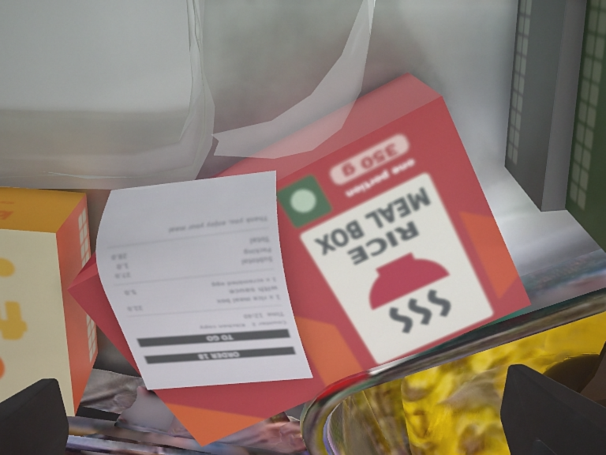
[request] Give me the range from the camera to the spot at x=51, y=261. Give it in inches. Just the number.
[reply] 10.1
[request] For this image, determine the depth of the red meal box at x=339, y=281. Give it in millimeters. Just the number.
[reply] 252
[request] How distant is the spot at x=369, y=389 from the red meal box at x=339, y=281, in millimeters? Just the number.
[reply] 132
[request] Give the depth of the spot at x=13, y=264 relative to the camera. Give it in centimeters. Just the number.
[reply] 25.6
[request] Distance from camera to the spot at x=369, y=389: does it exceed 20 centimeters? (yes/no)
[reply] Yes.
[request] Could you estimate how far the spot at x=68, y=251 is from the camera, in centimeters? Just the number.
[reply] 26.9
